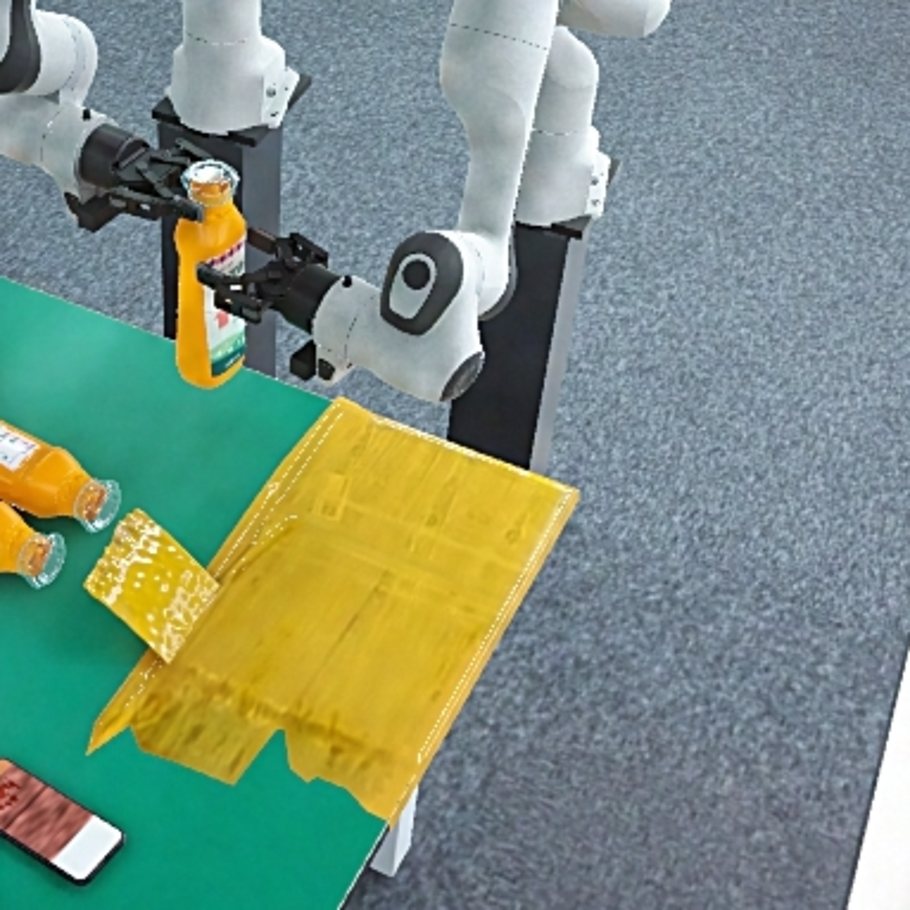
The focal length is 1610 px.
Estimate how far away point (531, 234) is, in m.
2.249
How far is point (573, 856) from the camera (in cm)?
238.2
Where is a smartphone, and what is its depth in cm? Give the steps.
Pixel: (60, 837)
Edge pixels: (21, 850), (59, 791)
Apparent size = √((59 - 21)² + (850 - 791)²) = 70 px
Real size ≈ 6.9 cm
Distance = focal length · real size / apparent size = 1610 · 6.9 / 70 = 158.7 cm
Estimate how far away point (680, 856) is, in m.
2.395
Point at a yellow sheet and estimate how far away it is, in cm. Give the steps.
Pixel: (343, 552)
Edge pixels: (214, 556), (466, 698)
Apparent size = √((466 - 214)² + (698 - 556)²) = 289 px
Real size ≈ 33.7 cm
Distance = focal length · real size / apparent size = 1610 · 33.7 / 289 = 187.7 cm
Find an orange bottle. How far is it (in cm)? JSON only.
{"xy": [215, 329], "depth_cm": 189.9}
